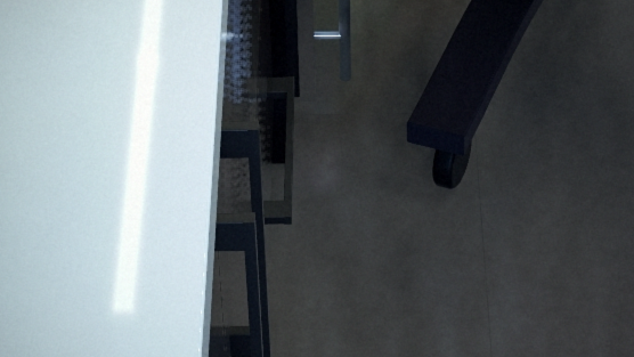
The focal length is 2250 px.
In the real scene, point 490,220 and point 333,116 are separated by 0.26 meters, point to point.
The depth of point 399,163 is 2.67 meters.
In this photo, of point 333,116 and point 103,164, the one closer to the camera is point 103,164.
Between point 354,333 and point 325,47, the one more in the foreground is point 354,333.
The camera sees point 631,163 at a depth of 2.66 meters.
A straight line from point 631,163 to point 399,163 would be 0.27 meters long.
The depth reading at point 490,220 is 2.59 meters.
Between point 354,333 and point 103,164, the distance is 1.12 meters.
